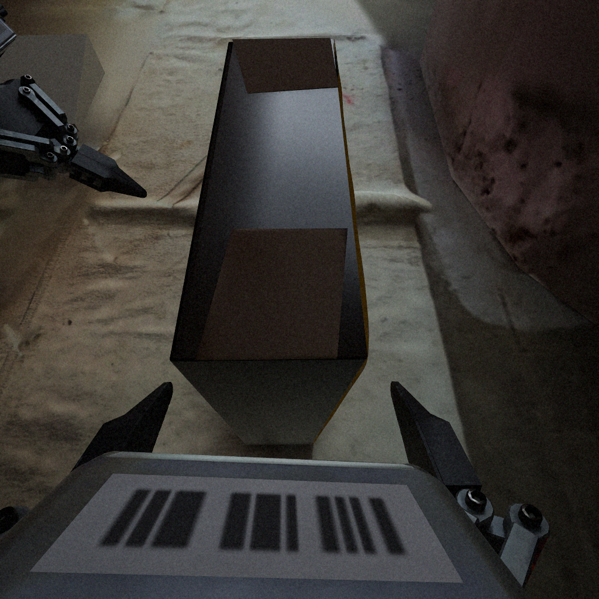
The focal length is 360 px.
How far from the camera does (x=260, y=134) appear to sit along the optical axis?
0.24 meters

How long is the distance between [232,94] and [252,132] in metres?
0.05

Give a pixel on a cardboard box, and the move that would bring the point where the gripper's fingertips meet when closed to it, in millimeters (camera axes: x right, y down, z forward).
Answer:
(255, 294), offset (-13, -37, -2)

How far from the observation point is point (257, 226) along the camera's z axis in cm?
19.5

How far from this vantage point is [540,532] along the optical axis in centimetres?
9.3

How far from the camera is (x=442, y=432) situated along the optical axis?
125 millimetres

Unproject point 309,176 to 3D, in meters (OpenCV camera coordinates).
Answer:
(0.006, -0.074, 0.215)

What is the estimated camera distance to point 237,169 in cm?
21.9

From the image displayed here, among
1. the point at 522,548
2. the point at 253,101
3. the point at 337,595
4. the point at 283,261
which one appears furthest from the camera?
the point at 253,101

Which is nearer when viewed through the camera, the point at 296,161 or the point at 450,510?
the point at 450,510

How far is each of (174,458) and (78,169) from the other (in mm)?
336

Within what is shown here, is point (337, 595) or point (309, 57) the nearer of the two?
point (337, 595)

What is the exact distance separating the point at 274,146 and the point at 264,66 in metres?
0.10

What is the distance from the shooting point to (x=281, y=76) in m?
0.27

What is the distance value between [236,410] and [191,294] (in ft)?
0.33

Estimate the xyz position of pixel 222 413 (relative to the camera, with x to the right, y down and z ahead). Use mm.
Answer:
(-53, 79, 245)

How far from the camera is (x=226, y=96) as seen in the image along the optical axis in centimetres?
25.8

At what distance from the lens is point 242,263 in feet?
0.60
